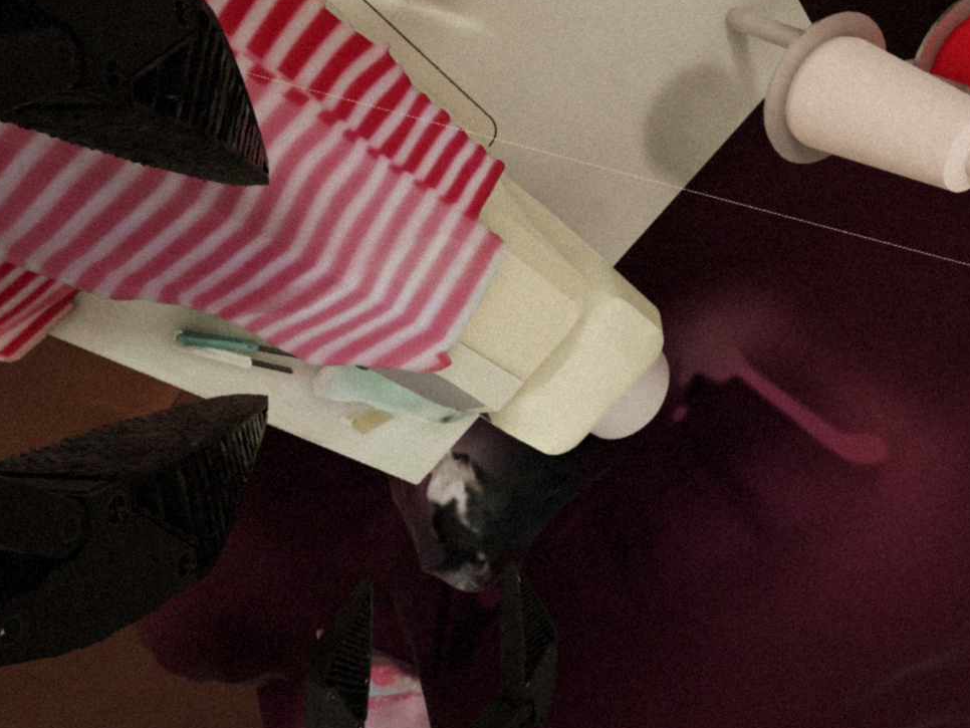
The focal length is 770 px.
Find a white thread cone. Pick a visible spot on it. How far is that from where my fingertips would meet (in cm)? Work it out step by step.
Where the fingertips would meet: at (256, 290), depth ≈ 19.6 cm
White thread cone: at (932, 114), depth ≈ 39.6 cm
Forward = object depth - fingertip depth = 39.6 - 19.6 = 20.0 cm
Right of the fingertips ≈ 27.1 cm
Down from the fingertips ≈ -9.9 cm
Total distance = sqrt(forward^2 + right^2 + down^2) = sqrt(20.0^2 + 27.1^2 + (-9.9)^2) = 35.1 cm
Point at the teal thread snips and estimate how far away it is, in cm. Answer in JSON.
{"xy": [200, 345], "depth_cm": 56.5}
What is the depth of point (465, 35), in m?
0.540
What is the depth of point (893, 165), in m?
0.422
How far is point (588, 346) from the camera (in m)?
0.417
